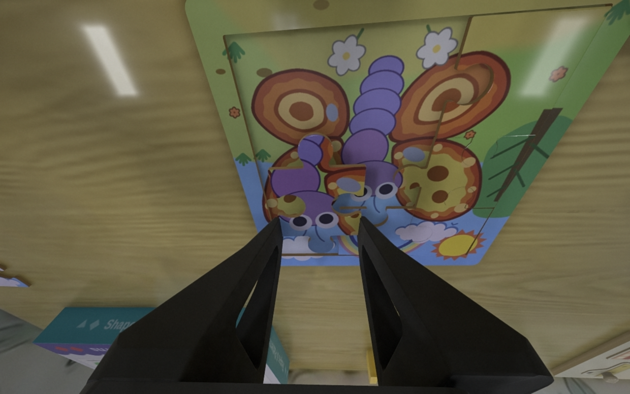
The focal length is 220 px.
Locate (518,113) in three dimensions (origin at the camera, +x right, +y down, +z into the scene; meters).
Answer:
(0.084, -0.035, 0.089)

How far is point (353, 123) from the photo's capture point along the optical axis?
9.7 centimetres

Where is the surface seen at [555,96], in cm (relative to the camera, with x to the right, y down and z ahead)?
(9.5, -3.9, 8.5)

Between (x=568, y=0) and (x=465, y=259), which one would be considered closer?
(x=568, y=0)

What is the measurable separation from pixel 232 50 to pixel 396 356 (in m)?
0.118

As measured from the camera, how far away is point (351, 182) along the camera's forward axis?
0.097 meters

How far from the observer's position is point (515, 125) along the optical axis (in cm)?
9.2

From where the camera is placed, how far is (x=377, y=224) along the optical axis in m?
0.134

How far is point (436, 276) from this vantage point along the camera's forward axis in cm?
6.3

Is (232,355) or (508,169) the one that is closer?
(232,355)

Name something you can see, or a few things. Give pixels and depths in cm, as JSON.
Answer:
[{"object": "cream vehicle puzzle board", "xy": [595, 359], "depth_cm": 24.8}]

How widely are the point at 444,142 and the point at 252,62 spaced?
8.9cm

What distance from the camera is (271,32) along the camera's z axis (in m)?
0.078

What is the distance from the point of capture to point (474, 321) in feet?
0.155

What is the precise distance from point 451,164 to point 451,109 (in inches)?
1.07

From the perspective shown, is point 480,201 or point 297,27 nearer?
point 297,27

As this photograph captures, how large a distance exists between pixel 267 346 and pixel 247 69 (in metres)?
0.115

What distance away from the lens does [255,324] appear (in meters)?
0.091
